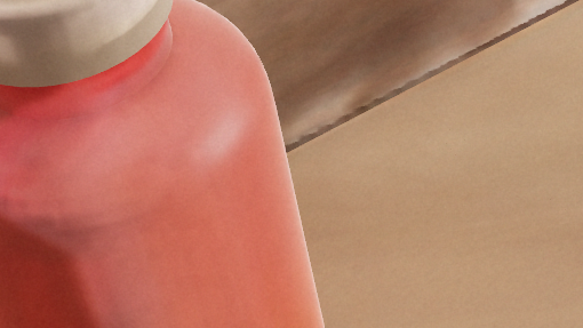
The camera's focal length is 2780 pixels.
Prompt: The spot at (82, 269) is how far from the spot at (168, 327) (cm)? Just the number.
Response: 2.3

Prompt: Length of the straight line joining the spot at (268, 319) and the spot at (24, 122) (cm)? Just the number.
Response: 6.6

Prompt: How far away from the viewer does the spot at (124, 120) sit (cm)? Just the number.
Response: 52.2

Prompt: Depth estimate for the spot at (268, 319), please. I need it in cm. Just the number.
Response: 55.4

